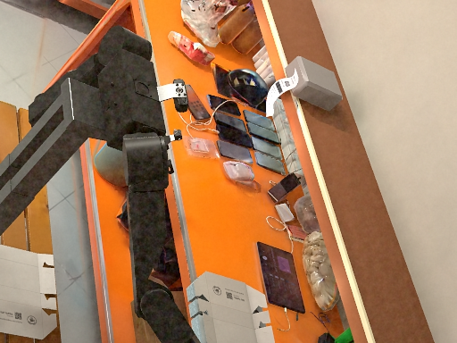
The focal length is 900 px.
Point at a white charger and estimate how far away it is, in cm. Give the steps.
Location: (285, 215)
Opposite edges: (279, 204), (289, 221)
Size in the image = sqrt((289 - 279)^2 + (221 - 204)^2) = 20 px
Actual size ≈ 7.5 cm
Distance from the camera = focal length * actual size / size in the image = 900 * 7.5 / 20 = 337.5 cm
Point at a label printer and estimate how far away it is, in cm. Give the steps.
Location: (315, 91)
Opposite edges: (285, 70), (342, 97)
Size in the image = sqrt((342 - 285)^2 + (97 - 70)^2) = 63 px
Actual size ≈ 23.3 cm
Distance from the camera = focal length * actual size / size in the image = 900 * 23.3 / 63 = 332.9 cm
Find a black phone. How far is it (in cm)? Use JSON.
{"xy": [223, 136], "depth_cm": 348.5}
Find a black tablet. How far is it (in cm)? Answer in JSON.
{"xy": [276, 264], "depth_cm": 322.1}
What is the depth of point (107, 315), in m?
3.505
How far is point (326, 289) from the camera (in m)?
3.203
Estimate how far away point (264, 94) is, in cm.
374.0
